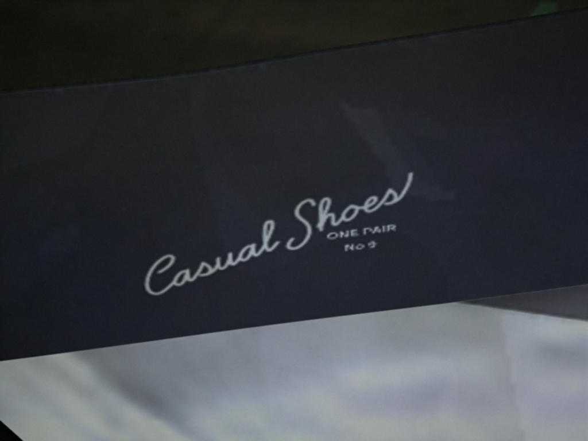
The point at (272, 103) lies at roughly 0.460 metres from the camera.
The point at (90, 375) lies at roughly 0.662 metres from the camera.
The point at (517, 14) lies at roughly 0.619 metres from the camera.
The point at (515, 357) lies at roughly 0.591 metres from the camera.
